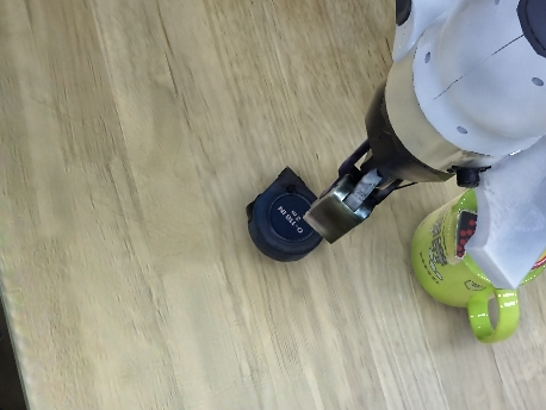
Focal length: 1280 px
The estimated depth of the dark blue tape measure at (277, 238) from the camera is nine hundred ninety-six millimetres.
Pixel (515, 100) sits six hundred twenty-one millimetres from the camera.
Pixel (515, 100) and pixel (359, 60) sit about four hundred seventy-four millimetres from each other.
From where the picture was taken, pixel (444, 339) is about one thousand forty-six millimetres away.
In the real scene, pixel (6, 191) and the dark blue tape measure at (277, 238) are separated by two hundred fourteen millimetres, point to point.
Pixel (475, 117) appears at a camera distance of six hundred fifty-seven millimetres.
